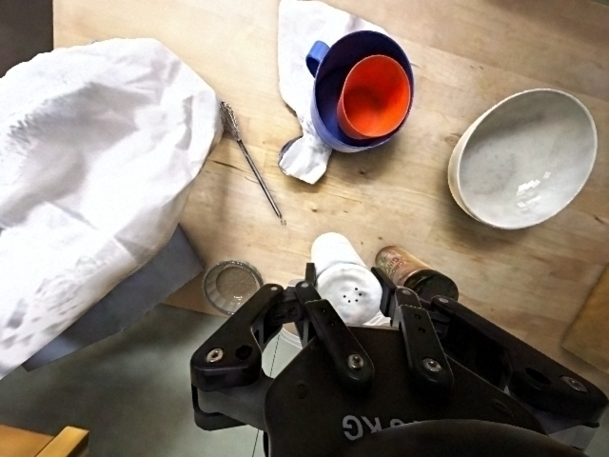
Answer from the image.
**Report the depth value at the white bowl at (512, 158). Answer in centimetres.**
24.1 centimetres

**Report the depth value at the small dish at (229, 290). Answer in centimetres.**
28.7 centimetres

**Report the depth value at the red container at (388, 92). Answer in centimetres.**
21.2 centimetres

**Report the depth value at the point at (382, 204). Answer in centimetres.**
26.5 centimetres

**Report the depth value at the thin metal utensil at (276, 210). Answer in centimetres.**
26.2 centimetres

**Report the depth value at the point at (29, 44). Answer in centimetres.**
33.8 centimetres

